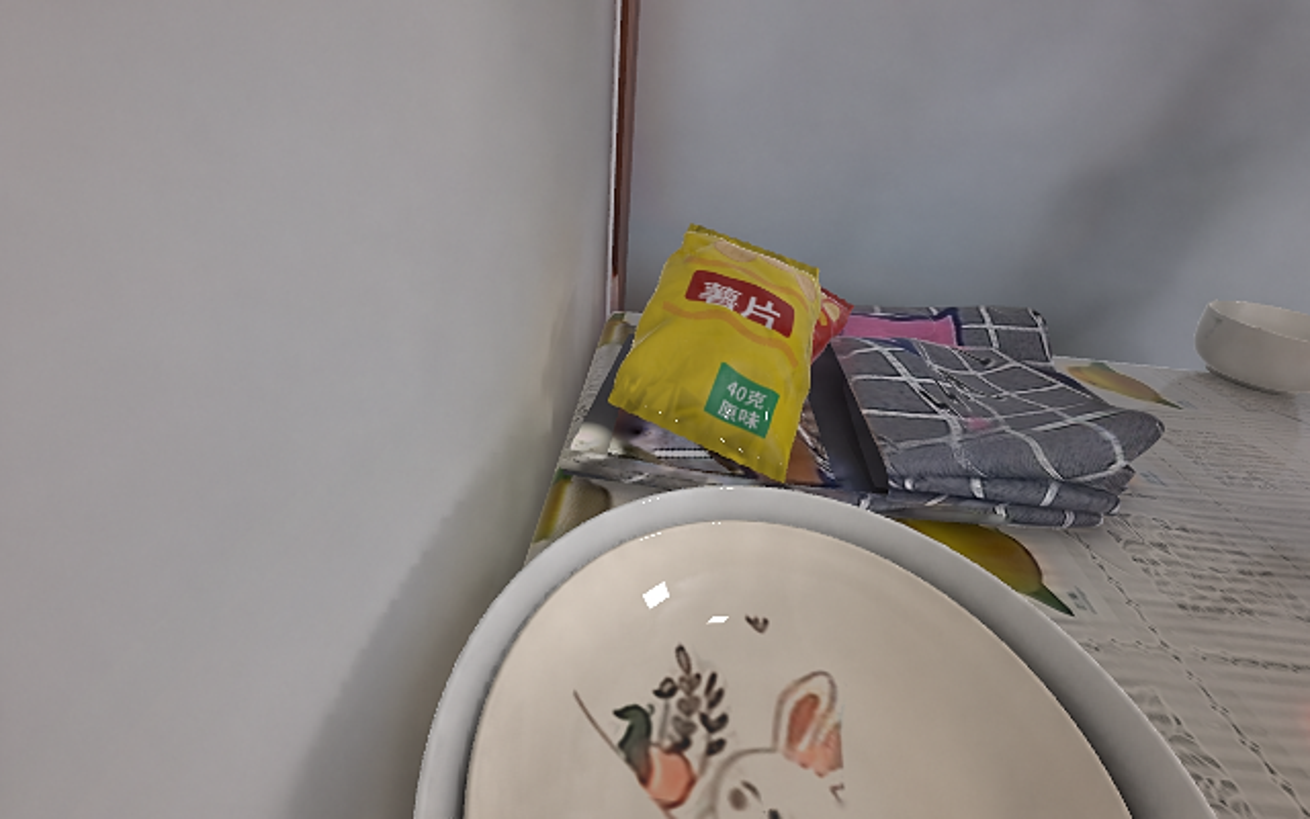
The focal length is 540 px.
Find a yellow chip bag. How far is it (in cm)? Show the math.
Location: (739, 369)
Edge pixels: (640, 317), (810, 378)
Size in pixels = sqrt((810 - 640)^2 + (378 - 317)^2) = 181 px
True size: about 11.2 cm
Depth = focal length * true size / size in pixels = 540 * 11.2 / 181 = 33.4 cm
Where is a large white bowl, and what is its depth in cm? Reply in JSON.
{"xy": [1059, 666], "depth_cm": 17.8}
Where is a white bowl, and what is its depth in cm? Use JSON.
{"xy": [1259, 357], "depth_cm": 51.0}
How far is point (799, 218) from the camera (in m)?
0.648
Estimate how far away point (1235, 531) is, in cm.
34.5
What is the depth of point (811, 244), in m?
0.663
